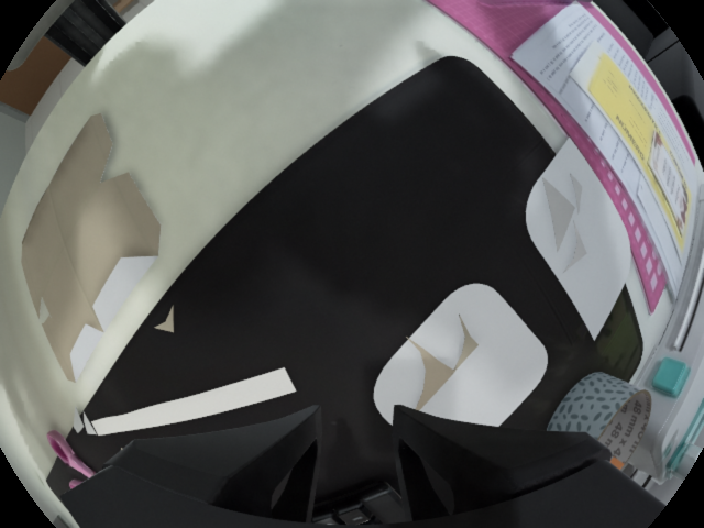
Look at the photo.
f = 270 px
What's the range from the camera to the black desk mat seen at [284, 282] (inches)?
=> 5 inches
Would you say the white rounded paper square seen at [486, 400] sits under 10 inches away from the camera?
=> yep
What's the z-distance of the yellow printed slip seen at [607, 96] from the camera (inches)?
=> 5 inches
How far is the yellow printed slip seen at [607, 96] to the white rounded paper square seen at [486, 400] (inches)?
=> 10 inches
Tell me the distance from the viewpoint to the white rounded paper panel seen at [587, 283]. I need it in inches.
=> 5 inches
